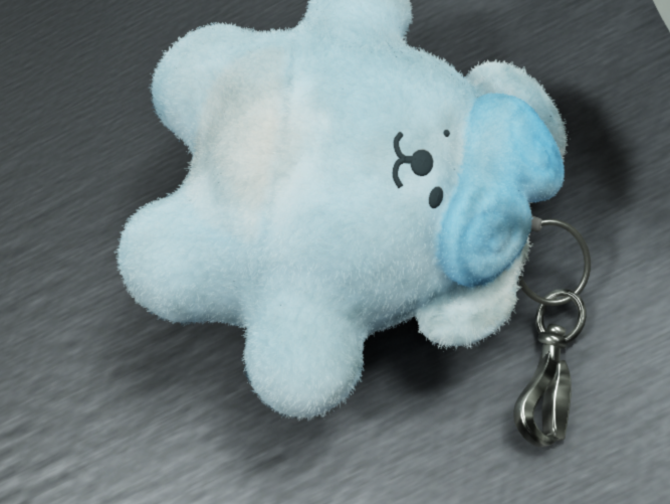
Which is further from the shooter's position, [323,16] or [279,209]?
[323,16]

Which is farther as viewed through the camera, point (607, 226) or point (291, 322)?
point (607, 226)

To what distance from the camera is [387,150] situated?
0.260 m

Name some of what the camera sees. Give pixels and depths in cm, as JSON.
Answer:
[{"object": "light blue doll", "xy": [380, 184], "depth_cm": 25.8}]

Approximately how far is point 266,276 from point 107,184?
0.280 feet

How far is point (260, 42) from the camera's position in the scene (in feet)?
0.912

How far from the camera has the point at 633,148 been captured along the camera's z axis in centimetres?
29.6

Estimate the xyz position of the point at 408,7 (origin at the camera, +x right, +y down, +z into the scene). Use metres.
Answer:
(0.016, -0.054, 0.291)

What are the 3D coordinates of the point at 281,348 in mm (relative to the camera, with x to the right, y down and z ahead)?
(-11, 19, 262)

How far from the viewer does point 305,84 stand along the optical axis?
0.267 meters

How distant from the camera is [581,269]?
28.9 cm

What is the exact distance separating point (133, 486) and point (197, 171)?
0.251ft

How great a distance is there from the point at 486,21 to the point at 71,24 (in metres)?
0.116

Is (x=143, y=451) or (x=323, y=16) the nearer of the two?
(x=323, y=16)

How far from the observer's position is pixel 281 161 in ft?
0.861

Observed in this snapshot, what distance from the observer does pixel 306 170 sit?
261 millimetres

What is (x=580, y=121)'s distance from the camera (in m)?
0.302

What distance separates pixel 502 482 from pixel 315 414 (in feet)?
0.140
